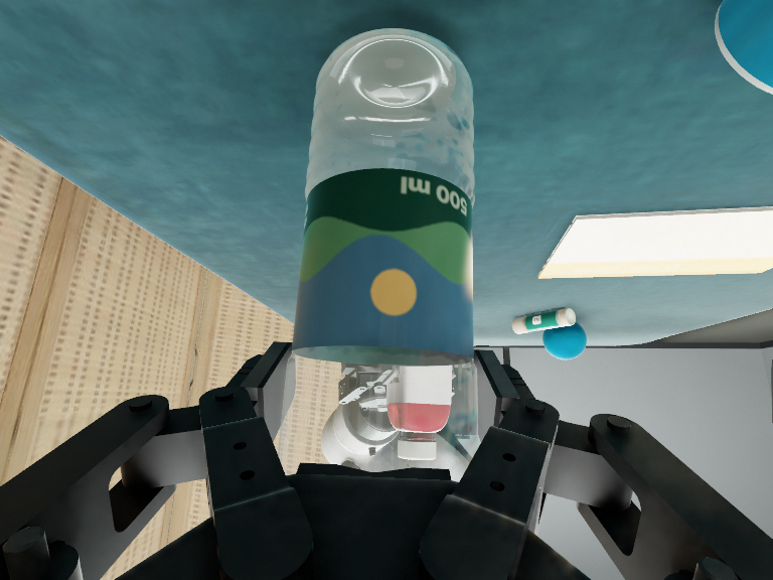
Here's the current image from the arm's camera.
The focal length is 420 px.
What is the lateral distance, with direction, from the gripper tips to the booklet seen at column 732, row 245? 11.2 in right
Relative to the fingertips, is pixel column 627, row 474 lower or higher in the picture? lower
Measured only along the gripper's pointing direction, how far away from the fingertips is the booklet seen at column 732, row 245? around 8.4 in
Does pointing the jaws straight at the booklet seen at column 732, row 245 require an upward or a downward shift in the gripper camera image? up
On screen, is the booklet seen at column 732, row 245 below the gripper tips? no
